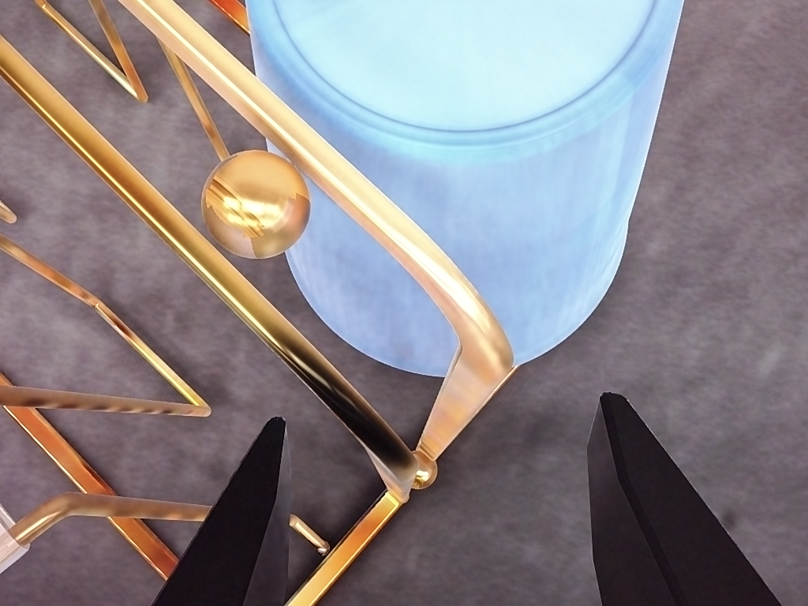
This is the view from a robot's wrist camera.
**Question:** Is the spot at x=729, y=72 located at the right of the gripper, in this picture?
**Answer:** yes

**Question:** Is the spot at x=379, y=139 at a distance of less than 9 cm from the tips of the gripper fingers?
**Answer:** yes

**Question:** What's the depth of the spot at x=729, y=72 in this frame, in centimetres?
**Answer:** That's 26.6 cm.

**Question:** How much farther forward along the gripper's pointing direction is the spot at x=439, y=92 than the fingertips, in centimetres?
**Answer:** Estimated 2.5 cm.

